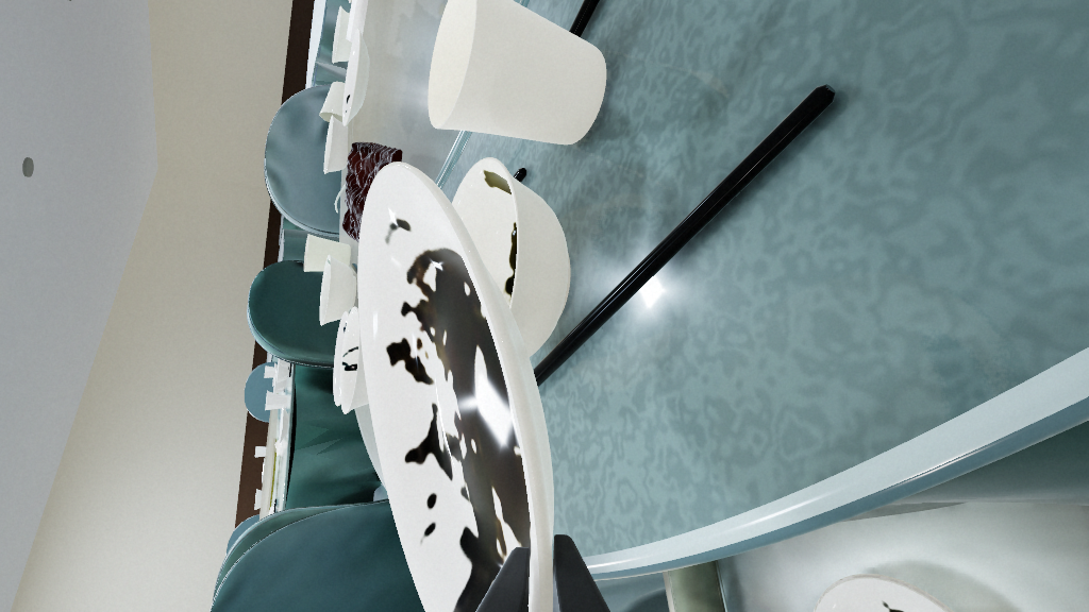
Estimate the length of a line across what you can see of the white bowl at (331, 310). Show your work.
Physical size: about 9.4 cm
Edge pixels: (335, 320), (341, 262)
Size in pixels = sqrt((341 - 335)^2 + (320 - 262)^2) = 58 px
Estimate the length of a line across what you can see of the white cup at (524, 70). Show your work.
Physical size: about 9.1 cm
Edge pixels: (431, 58), (606, 81)
Size in pixels = sqrt((606 - 431)^2 + (81 - 58)^2) = 177 px
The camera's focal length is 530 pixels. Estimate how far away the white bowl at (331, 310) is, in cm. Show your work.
Distance = focal length * physical size / size in pixels = 530 * 9.4 / 58 = 85.9 cm
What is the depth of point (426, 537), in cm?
18.4
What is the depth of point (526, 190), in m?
0.252
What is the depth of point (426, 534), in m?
0.184
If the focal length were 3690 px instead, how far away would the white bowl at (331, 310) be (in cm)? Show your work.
Distance = focal length * physical size / size in pixels = 3690 * 9.4 / 58 = 598.0 cm
